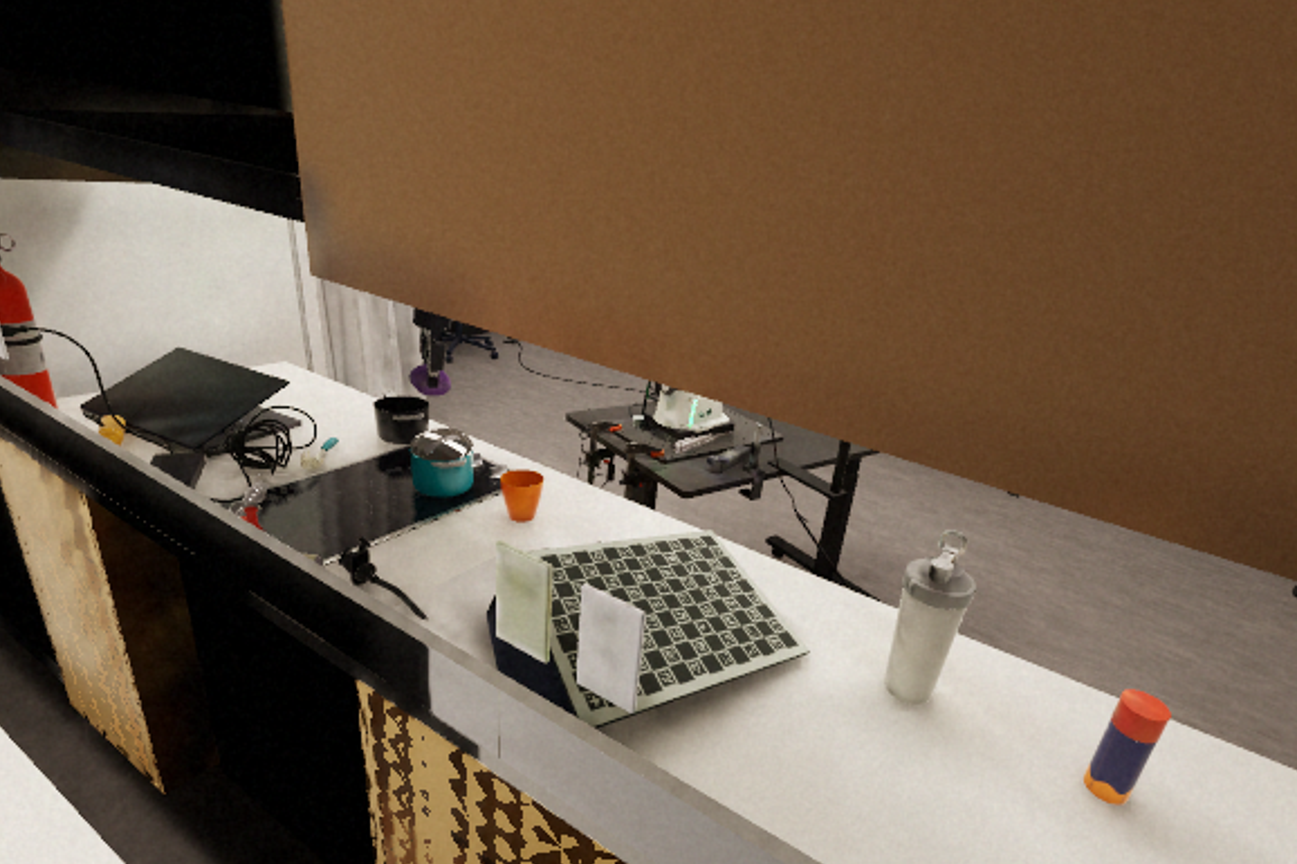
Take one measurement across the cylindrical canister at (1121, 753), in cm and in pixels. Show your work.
True span ≈ 14.2 cm
Endpoints: (1099, 798), (1150, 696)
Span in the image = √((1150 − 1099)² + (798 − 696)²) = 114 px
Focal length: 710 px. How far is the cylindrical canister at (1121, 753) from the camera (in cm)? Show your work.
Distance = focal length × true span ÷ span in the image = 710 × 14.2 ÷ 114 = 88.4 cm
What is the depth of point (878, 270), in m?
0.425
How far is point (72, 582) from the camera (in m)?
1.445
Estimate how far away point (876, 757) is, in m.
0.880
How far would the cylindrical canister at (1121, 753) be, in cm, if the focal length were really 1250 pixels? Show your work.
Distance = focal length × true span ÷ span in the image = 1250 × 14.2 ÷ 114 = 155.7 cm
